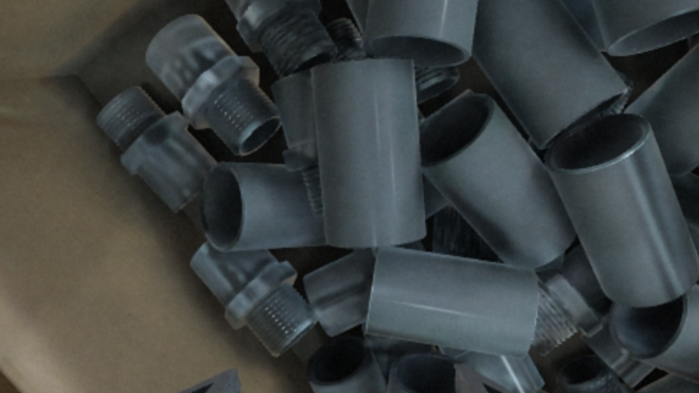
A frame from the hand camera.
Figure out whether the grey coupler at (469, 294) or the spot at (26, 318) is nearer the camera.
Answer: the spot at (26, 318)
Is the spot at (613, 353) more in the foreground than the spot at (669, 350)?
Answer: no
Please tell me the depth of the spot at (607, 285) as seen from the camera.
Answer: 18.5 centimeters
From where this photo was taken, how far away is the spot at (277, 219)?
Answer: 19.6 centimeters
